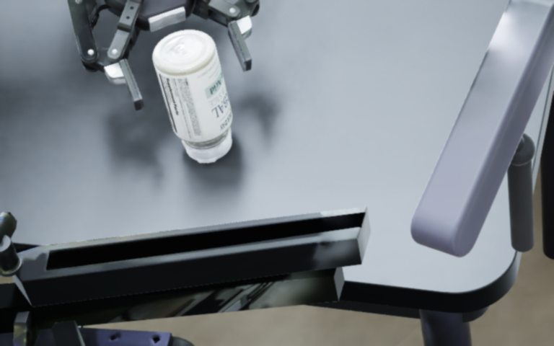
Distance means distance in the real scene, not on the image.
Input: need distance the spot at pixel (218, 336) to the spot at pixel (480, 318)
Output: ~0.36 meters
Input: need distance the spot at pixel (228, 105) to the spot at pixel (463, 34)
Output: ~0.22 meters
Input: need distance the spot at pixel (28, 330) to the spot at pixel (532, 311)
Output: ~1.02 meters
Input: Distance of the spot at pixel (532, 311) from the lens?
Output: ~1.93 meters
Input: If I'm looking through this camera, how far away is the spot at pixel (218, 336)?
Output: ~1.99 meters
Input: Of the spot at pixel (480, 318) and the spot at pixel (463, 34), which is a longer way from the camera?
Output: The spot at pixel (480, 318)
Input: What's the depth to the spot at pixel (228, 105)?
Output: ~1.15 meters
